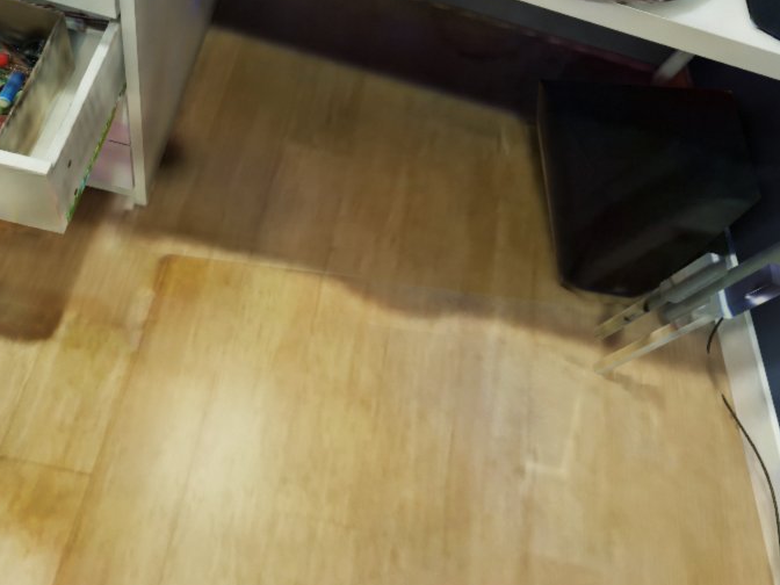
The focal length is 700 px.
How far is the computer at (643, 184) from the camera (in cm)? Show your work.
Physical span ~ 40.8 cm
Edge pixels: (546, 198), (753, 169)
Apparent span = sqrt((753 - 546)**2 + (198 - 169)**2) = 209 px
Depth = focal length * physical span / apparent span = 700 * 40.8 / 209 = 136.7 cm
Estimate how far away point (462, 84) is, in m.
1.573
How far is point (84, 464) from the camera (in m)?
1.034
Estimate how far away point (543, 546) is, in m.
1.130
